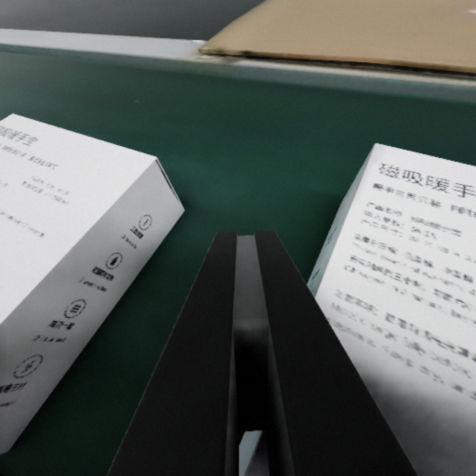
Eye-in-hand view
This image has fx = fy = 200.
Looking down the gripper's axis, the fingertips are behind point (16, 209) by 2.6 centimetres.
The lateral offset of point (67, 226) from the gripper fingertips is 7.1 centimetres left.
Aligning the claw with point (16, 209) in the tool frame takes 10.0 centimetres left and 1.5 centimetres up.
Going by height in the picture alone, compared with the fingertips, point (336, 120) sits higher.
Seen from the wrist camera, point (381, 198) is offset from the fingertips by 4.9 centimetres right.
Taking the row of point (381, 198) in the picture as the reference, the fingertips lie below it.
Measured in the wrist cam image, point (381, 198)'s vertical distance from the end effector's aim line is 2.2 centimetres up.
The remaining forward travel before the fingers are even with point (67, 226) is 1.7 centimetres.
